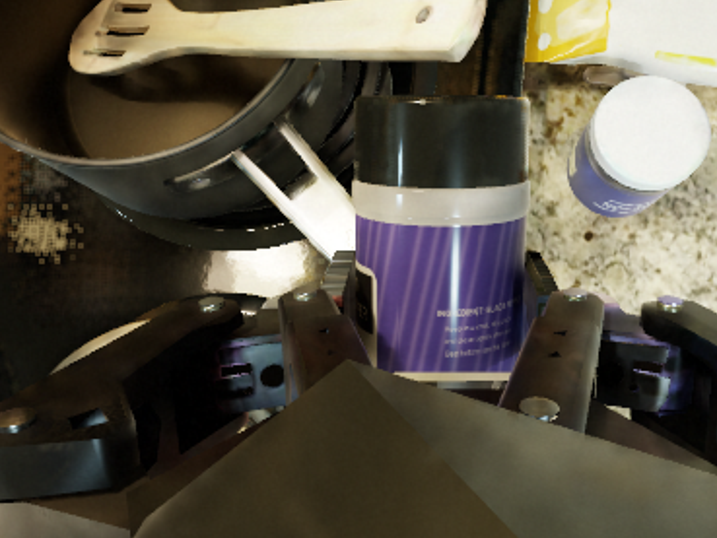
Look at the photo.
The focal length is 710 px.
The z-distance from the camera to the wooden spatula near (410, 32) is 23.7 centimeters.
In this image, the depth of the surface at (20, 309) is roughly 42.6 centimeters.
The range from the camera to the surface at (607, 68) is 46.0 centimeters.
The surface at (232, 146) lies at roughly 31.9 centimeters from the camera.
